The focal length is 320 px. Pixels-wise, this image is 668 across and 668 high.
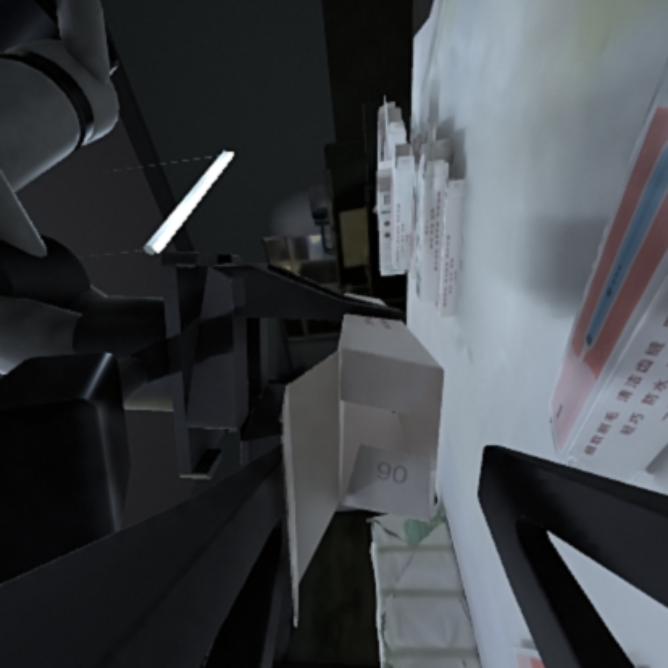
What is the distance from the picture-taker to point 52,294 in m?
0.154

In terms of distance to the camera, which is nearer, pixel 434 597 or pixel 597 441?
pixel 597 441

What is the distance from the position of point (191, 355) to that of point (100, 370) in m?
0.051

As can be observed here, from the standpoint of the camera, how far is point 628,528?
1.47 inches

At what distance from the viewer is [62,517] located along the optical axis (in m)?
0.064

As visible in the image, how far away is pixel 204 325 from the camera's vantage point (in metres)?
0.132

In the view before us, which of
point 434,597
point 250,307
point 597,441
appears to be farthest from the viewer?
point 434,597

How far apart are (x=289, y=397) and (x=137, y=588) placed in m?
0.040

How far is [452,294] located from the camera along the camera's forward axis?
484 millimetres

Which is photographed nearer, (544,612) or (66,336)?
(544,612)

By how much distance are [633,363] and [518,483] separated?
0.105 metres

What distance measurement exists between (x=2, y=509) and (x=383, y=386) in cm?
8.4

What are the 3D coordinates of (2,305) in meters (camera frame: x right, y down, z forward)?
(-0.136, -0.011, 0.130)

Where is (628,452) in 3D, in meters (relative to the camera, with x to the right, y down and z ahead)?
(0.130, 0.053, 0.143)

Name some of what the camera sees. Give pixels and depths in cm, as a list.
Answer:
- open box [371,383]: 8.9 cm

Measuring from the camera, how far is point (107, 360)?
0.089 metres

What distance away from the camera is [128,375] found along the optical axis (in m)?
0.122

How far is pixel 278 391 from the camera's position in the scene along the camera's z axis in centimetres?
19.1
